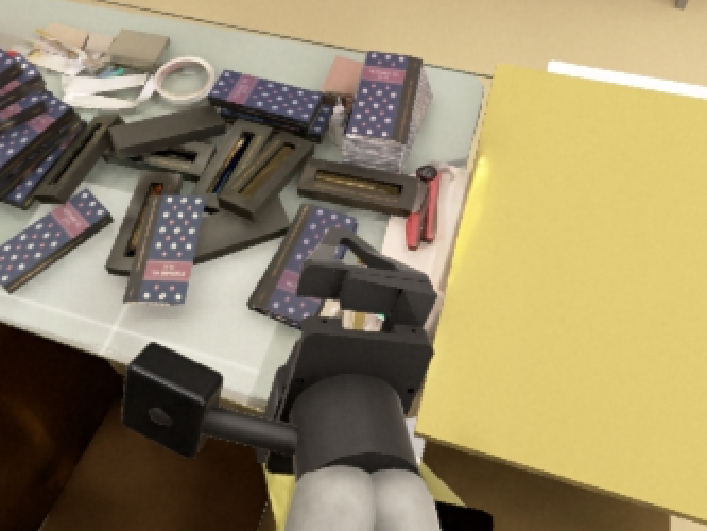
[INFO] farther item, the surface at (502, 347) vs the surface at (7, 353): the surface at (7, 353)
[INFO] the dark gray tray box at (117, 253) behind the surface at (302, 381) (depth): 48.5 cm
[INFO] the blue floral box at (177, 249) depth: 78.4 cm
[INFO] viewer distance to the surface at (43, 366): 112.6 cm
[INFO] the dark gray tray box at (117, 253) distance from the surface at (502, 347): 49.6 cm
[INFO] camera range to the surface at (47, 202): 83.5 cm
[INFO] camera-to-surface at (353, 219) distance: 81.5 cm
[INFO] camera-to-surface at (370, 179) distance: 84.9 cm
